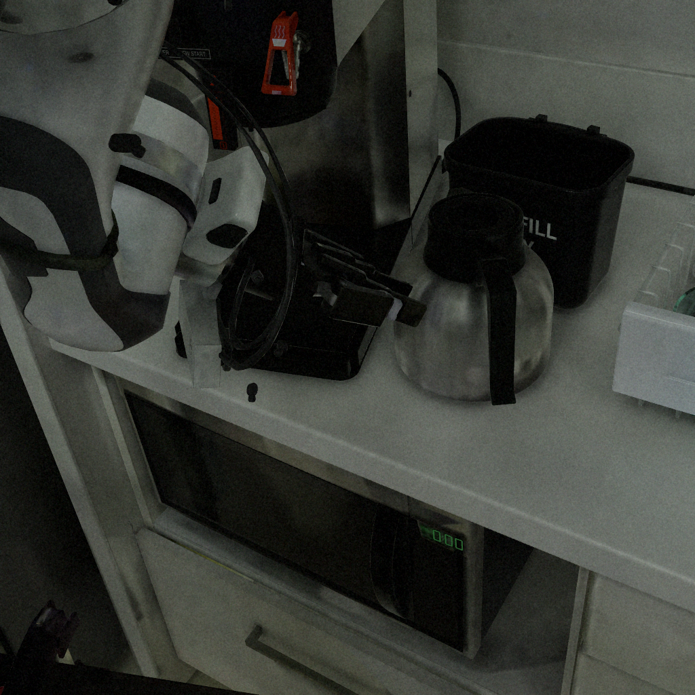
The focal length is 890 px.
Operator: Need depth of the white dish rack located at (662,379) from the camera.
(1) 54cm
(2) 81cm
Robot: (2) 81cm
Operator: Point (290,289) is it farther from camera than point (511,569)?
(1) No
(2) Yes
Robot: (1) No
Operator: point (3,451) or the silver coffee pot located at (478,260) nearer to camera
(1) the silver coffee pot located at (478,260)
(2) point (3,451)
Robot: (1) the silver coffee pot located at (478,260)
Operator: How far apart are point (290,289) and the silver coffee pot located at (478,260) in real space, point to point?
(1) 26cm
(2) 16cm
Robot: (1) 26cm
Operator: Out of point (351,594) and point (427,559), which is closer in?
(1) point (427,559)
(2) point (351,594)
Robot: (1) point (427,559)
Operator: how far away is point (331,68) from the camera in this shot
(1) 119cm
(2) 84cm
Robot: (2) 84cm
